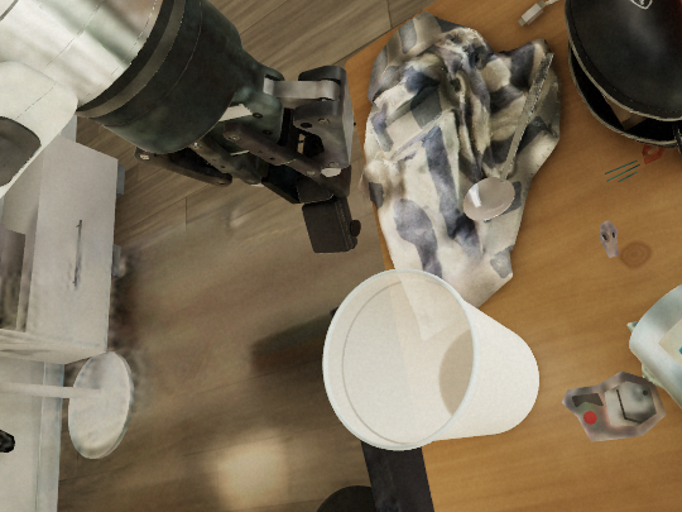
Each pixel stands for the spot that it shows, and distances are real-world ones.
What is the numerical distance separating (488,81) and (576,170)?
0.383 ft

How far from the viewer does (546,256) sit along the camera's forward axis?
526 millimetres

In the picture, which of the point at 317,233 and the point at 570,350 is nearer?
the point at 317,233

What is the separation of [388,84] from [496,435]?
340 millimetres

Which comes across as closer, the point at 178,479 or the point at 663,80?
the point at 663,80

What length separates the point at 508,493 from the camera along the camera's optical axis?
49.7 cm

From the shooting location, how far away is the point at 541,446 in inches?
19.36

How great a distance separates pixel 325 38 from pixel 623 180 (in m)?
1.78

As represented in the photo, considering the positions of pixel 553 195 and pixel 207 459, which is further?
pixel 207 459

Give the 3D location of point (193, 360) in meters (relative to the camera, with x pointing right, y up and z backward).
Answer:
(-0.485, -0.345, -2.149)

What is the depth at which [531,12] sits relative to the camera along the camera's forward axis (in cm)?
58.1

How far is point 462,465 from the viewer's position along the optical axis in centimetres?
52.4

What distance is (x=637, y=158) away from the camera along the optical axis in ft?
1.65

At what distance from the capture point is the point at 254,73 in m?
0.30

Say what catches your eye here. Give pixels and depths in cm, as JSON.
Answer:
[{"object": "black case", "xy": [624, 25], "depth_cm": 43.8}, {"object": "translucent plastic bin", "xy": [428, 374], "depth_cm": 54.5}, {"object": "metal spoon", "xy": [481, 196], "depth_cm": 54.9}]

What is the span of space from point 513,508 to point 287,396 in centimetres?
142.2

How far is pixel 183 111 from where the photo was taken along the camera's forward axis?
11.02 inches

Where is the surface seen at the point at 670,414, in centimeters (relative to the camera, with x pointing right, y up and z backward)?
(21.6, -10.4, -44.8)
